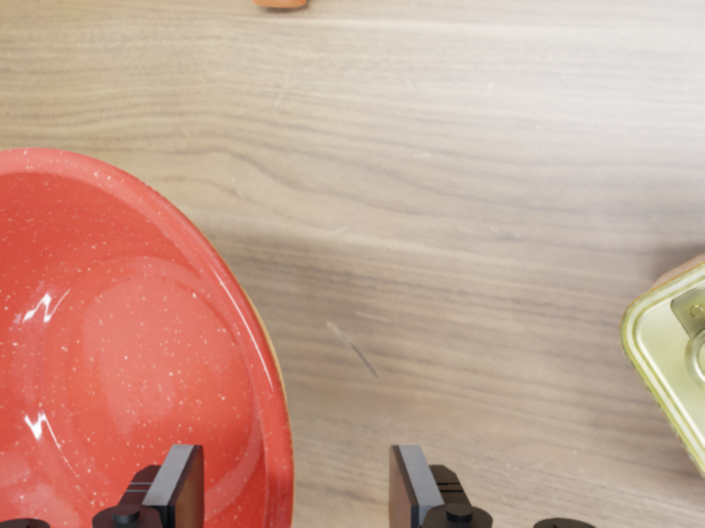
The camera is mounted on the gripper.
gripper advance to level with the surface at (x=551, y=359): 18.7 centimetres
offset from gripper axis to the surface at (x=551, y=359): 11.4 centimetres right; 1.6 centimetres down
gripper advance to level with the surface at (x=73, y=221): 8.0 centimetres
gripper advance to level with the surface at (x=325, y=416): 24.0 centimetres
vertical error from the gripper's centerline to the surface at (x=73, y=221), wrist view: 5.7 centimetres up
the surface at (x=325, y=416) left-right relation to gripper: Right
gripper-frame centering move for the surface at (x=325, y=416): 1.1 centimetres right; 6.0 centimetres down
